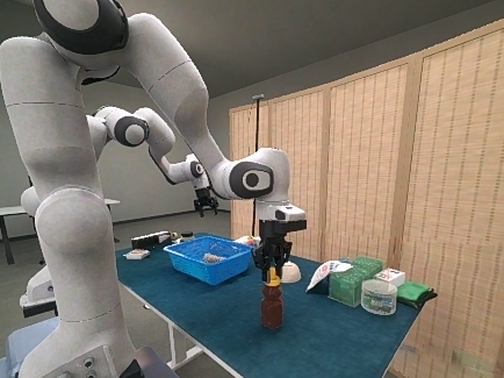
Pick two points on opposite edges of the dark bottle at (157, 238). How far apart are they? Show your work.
Actual span ≈ 24.4 cm
Edge pixels: (132, 245), (174, 235)
Span in pixels = sqrt((174 - 132)^2 + (245 - 235)^2) = 43 px
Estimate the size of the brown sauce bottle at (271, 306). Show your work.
Actual span ≈ 11.6 cm
Edge pixels: (271, 286), (271, 328)
Span in pixels = 328 - 286 = 42 px
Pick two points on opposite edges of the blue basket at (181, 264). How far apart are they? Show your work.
Actual span ≈ 37.0 cm
Edge pixels: (163, 249), (246, 268)
Span in pixels = sqrt((246 - 163)^2 + (268 - 249)^2) = 85 px
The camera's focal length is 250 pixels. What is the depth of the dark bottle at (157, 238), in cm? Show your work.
Depth = focal length * actual span / span in pixels = 250 * 24.4 / 43 = 141.9 cm
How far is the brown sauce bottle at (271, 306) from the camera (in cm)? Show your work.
Depth = focal length * actual span / span in pixels = 250 * 11.6 / 42 = 69.0 cm
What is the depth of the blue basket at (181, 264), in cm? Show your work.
Depth = focal length * actual span / span in pixels = 250 * 37.0 / 85 = 108.8 cm
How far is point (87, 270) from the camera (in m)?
0.460
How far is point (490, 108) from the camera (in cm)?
100.8
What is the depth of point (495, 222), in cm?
103.2
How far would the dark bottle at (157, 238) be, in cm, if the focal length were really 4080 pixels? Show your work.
Depth = focal length * actual span / span in pixels = 4080 * 24.4 / 43 = 2315.2 cm
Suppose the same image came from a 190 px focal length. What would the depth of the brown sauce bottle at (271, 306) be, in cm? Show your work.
Depth = focal length * actual span / span in pixels = 190 * 11.6 / 42 = 52.5 cm
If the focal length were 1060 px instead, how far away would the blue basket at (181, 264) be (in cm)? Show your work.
Depth = focal length * actual span / span in pixels = 1060 * 37.0 / 85 = 461.4 cm
